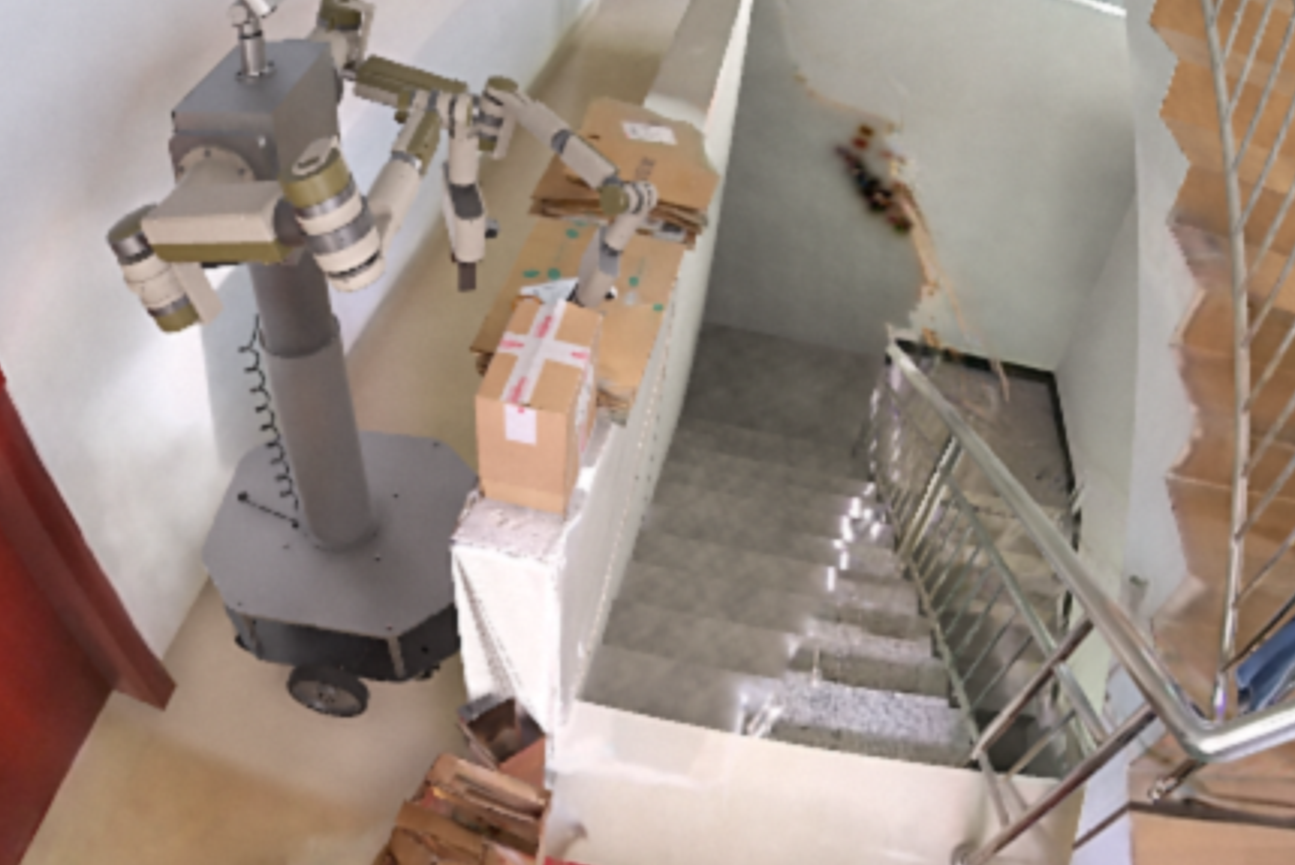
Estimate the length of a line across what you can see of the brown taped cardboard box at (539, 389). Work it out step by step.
True size ≈ 34.5 cm
Opposite edges: (516, 503), (559, 298)
Apparent size = sqrt((559 - 516)^2 + (503 - 298)^2) = 209 px
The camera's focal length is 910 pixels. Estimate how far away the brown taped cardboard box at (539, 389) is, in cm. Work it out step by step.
Distance = focal length * true size / apparent size = 910 * 34.5 / 209 = 150.2 cm
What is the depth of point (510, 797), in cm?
163.4
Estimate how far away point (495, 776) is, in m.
1.61
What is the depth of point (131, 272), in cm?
103.0
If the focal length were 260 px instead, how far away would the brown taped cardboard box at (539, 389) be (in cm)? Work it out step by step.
Distance = focal length * true size / apparent size = 260 * 34.5 / 209 = 42.9 cm
